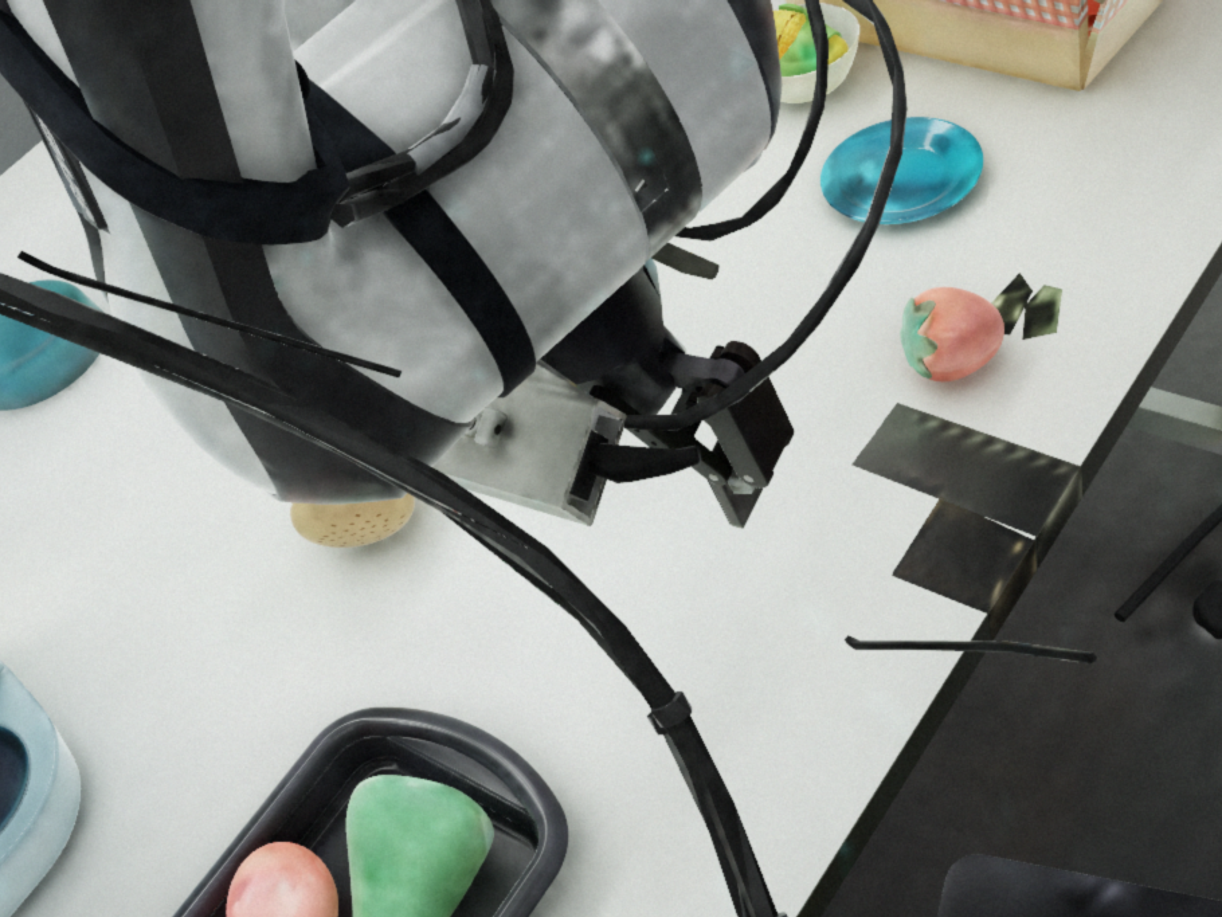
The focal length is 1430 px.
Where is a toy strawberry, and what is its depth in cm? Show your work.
Location: (943, 348)
Opposite edges: (900, 334), (1004, 334)
Apparent size = 1004 − 900 = 104 px
True size ≈ 5.4 cm
Depth = focal length × true size ÷ apparent size = 1430 × 5.4 ÷ 104 = 74.3 cm
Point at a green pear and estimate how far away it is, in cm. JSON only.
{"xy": [433, 865], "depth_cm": 62.3}
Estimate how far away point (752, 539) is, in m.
0.749
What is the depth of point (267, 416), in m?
0.241
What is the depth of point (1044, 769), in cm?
144.6
